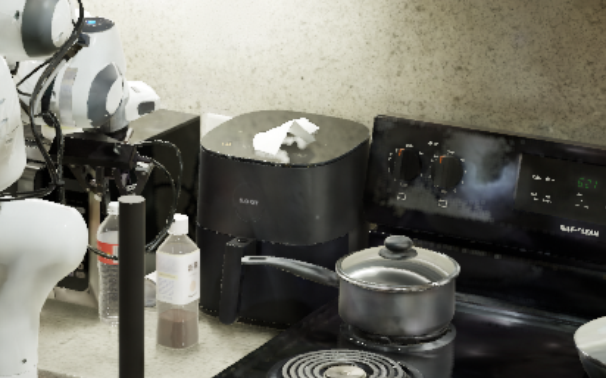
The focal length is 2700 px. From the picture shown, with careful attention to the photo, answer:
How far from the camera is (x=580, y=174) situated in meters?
4.25

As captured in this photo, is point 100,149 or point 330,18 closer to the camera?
point 100,149

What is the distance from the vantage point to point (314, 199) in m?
4.33

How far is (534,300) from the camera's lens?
4.34m

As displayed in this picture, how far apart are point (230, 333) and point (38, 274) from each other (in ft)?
2.27

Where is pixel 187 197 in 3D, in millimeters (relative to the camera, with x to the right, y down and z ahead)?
(-198, 15, 4622)

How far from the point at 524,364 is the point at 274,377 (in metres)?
0.39

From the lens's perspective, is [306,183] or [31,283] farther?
[306,183]

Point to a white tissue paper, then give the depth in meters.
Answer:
(300,125), 4.376 meters

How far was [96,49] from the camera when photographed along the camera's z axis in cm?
405.1

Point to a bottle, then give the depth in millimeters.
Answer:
(183, 271), 4268 millimeters

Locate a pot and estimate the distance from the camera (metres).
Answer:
[414,315], 4.187 metres

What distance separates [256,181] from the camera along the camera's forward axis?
4339 millimetres

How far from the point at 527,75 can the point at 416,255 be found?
37.0cm

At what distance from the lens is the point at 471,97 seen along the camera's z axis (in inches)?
174.82

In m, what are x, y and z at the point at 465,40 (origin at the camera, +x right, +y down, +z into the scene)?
(0.266, -0.243, 4.419)

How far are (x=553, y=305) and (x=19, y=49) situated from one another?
1.10 m

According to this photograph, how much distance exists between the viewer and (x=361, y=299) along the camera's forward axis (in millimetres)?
4203

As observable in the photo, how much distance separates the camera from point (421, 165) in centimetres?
436.4

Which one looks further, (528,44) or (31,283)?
(528,44)
